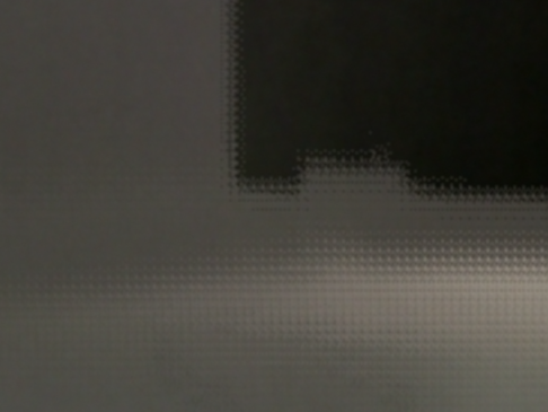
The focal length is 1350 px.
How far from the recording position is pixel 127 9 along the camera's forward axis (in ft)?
0.69

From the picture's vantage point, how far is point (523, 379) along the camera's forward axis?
22.0 centimetres

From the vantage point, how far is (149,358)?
227mm

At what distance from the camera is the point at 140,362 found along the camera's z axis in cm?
22.8

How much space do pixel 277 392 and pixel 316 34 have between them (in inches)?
2.38

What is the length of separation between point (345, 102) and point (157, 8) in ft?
0.11

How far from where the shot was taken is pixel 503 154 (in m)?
0.21

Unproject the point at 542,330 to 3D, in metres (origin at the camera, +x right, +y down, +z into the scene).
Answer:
(0.044, 0.020, 0.217)

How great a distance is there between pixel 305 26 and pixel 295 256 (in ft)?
0.12

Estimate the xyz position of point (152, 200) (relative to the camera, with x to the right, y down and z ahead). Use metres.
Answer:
(-0.019, -0.001, 0.219)

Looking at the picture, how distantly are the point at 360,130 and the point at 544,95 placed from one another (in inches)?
1.14

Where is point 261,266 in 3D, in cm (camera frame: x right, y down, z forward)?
(-0.2, 1.0, 22.0)

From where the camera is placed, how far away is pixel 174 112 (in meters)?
0.21

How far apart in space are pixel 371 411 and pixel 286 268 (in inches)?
1.12

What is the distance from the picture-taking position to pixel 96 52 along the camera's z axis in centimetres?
21.3

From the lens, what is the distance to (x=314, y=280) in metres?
0.22

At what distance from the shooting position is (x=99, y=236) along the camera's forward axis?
0.22m
